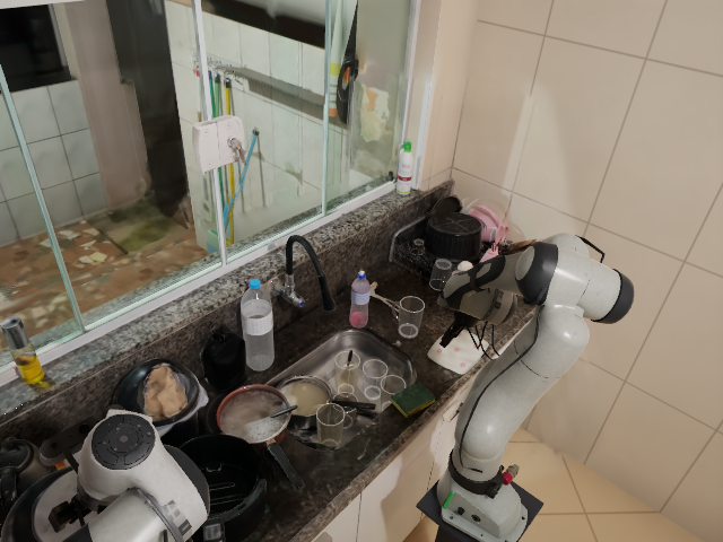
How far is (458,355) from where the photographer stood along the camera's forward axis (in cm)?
177.7

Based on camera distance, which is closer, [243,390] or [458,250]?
[243,390]

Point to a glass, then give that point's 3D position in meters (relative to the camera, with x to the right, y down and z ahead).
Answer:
(371, 391), at (0.031, 0.390, 1.774)

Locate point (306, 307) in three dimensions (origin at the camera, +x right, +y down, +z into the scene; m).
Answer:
(-0.189, 0.126, 1.887)

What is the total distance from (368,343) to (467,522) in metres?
0.698

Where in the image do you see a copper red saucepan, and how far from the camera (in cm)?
(263,435), 142.4 cm

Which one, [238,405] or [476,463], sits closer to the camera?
[476,463]

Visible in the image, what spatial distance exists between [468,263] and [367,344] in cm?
48.6

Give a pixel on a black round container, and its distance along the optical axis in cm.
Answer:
[462, 243], 198.2 cm

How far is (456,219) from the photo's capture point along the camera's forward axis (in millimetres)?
2075

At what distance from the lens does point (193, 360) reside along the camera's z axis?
5.163 feet

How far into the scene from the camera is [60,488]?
39.59 inches

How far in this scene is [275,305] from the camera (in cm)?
174.8

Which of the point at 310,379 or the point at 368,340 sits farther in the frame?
the point at 368,340

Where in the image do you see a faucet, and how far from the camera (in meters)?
(289, 281), 1.608 meters

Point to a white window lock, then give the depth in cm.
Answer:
(218, 145), 139.0 cm

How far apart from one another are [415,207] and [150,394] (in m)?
1.221

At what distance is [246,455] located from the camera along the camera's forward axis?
1.358 metres

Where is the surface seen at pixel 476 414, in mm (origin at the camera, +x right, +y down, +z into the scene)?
(226, 284, 1081)

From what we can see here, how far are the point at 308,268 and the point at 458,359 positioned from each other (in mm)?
566

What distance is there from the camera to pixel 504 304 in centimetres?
136.1

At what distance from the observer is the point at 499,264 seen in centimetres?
121.1

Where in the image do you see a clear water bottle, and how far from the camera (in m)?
(259,358), 1.639 m
